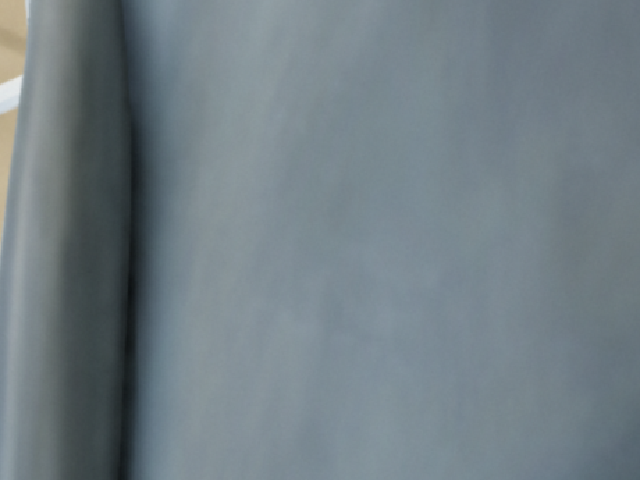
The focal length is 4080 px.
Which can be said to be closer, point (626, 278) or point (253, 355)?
point (626, 278)

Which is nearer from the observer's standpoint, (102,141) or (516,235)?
(516,235)

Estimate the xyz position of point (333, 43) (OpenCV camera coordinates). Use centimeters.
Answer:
(0.2, -2.2, 46.7)

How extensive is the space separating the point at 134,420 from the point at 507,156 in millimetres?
72

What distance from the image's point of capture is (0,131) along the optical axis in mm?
631

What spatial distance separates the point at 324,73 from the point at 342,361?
33 millimetres

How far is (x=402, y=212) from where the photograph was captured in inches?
18.03

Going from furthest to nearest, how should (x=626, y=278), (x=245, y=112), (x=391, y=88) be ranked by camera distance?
(x=245, y=112), (x=391, y=88), (x=626, y=278)

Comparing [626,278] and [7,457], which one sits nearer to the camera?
[626,278]

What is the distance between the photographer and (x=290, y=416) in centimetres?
47.4

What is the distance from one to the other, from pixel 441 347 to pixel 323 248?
23 millimetres

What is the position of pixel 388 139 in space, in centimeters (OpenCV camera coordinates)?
(0.8, -1.1, 45.8)

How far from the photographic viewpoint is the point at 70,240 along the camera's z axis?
0.484 meters

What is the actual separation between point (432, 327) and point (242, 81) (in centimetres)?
5.0

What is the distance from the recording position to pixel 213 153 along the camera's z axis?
0.493 meters

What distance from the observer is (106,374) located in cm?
48.9

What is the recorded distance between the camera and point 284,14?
1.581 ft

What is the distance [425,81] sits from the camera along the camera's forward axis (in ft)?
1.483

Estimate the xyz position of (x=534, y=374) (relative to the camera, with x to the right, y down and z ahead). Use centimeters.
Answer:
(2.3, 1.5, 43.9)

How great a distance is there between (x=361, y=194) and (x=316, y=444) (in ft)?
0.098

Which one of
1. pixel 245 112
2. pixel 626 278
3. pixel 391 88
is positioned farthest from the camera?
pixel 245 112

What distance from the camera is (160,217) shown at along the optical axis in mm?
498
